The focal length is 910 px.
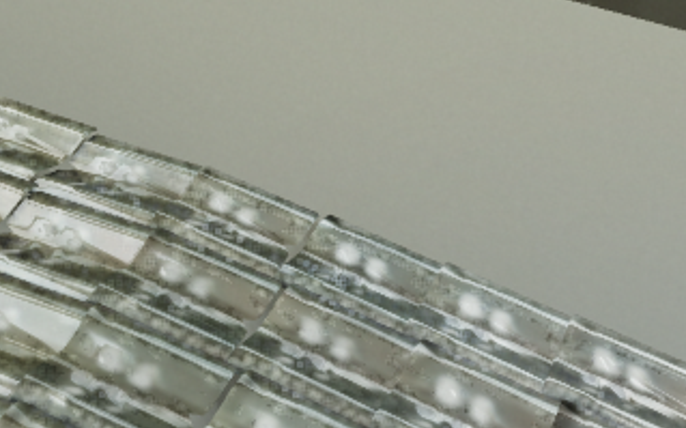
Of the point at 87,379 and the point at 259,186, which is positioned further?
the point at 259,186

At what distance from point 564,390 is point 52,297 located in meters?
0.058

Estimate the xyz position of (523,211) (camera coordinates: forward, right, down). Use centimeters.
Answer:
(13.3, 2.7, 0.0)

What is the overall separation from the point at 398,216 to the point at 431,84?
0.133 ft

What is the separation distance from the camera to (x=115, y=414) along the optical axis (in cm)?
9.4

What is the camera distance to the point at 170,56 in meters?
0.155

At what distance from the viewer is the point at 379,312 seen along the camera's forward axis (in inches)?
4.34

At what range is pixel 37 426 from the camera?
0.090m

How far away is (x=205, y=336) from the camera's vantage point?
0.104m

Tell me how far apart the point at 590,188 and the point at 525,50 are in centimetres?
4.7

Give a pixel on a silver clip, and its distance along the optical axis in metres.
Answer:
(29,319), 0.102 metres

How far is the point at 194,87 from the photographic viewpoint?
14.9 cm

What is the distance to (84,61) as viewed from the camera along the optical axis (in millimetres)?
150

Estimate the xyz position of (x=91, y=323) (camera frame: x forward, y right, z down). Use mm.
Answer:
(102, -27, 12)

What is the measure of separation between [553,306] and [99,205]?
0.060 m

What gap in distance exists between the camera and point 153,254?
4.44 inches
